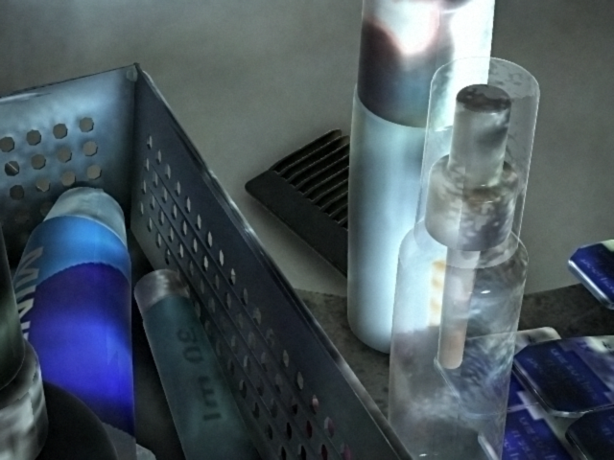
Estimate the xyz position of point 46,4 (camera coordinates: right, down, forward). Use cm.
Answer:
(-14.5, -12.5, 70.9)

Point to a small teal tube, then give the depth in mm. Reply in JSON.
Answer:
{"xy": [196, 363], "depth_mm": 362}

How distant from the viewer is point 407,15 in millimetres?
318

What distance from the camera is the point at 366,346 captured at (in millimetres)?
392

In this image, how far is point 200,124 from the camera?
2.380 feet

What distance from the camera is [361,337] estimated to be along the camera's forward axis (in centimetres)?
39.1

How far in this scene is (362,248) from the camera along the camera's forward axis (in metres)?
0.369

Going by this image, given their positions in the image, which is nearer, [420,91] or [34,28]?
[420,91]

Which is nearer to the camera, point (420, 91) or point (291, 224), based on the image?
point (420, 91)

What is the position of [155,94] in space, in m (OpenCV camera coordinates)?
(-0.046, -0.042, 0.391)

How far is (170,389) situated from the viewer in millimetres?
359

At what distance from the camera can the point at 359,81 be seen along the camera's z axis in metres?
0.344

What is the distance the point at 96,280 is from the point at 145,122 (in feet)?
0.209

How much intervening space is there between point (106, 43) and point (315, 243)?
0.194 metres

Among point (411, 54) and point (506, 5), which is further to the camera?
point (506, 5)

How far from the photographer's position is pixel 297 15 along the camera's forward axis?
2.482ft

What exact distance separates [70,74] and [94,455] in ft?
2.021

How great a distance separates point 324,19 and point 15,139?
382 mm
